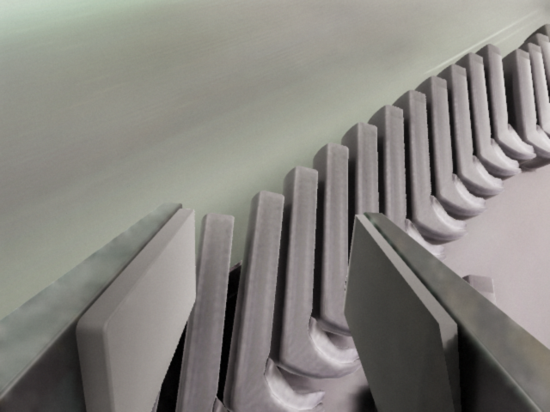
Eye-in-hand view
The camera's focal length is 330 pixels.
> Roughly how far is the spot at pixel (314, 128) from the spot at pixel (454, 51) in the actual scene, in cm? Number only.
30.2
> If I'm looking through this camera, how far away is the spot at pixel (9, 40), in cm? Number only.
33.3
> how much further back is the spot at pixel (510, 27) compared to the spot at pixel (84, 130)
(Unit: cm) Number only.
26.9
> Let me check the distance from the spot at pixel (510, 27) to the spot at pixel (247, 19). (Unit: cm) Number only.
47.0
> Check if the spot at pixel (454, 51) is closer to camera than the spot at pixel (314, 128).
no
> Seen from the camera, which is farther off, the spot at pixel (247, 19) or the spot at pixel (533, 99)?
spot at pixel (247, 19)
